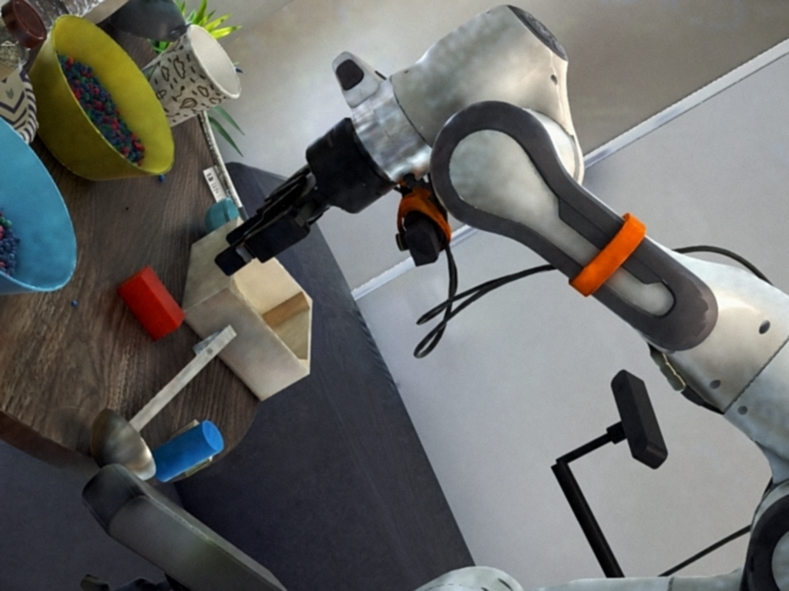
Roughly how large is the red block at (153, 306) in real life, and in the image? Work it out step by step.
Physical size ≈ 6.4 cm
Endpoints: (131, 275), (171, 331)
Size in the image = √((171 - 131)² + (331 - 275)²) = 69 px
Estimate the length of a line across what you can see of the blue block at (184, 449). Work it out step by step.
Physical size ≈ 2.9 cm
Endpoints: (177, 436), (193, 466)
Size in the image = √((193 - 177)² + (466 - 436)²) = 34 px
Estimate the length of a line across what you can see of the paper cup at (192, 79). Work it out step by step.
Physical size ≈ 7.7 cm
Endpoints: (173, 42), (208, 109)
Size in the image = √((208 - 173)² + (109 - 42)²) = 76 px
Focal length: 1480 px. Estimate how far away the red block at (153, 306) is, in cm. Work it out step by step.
Distance = focal length × physical size / size in the image = 1480 × 6.4 / 69 = 137.3 cm
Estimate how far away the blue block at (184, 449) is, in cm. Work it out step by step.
Distance = focal length × physical size / size in the image = 1480 × 2.9 / 34 = 126.2 cm
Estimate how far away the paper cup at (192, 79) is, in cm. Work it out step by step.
Distance = focal length × physical size / size in the image = 1480 × 7.7 / 76 = 149.9 cm
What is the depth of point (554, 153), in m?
1.146
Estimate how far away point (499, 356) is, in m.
2.690
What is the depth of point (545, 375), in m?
2.655
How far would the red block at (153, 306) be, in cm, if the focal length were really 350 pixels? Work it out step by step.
Distance = focal length × physical size / size in the image = 350 × 6.4 / 69 = 32.5 cm
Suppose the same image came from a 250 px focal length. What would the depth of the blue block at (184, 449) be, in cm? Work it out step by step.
Distance = focal length × physical size / size in the image = 250 × 2.9 / 34 = 21.3 cm
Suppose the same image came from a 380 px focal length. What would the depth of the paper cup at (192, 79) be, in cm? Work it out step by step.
Distance = focal length × physical size / size in the image = 380 × 7.7 / 76 = 38.5 cm
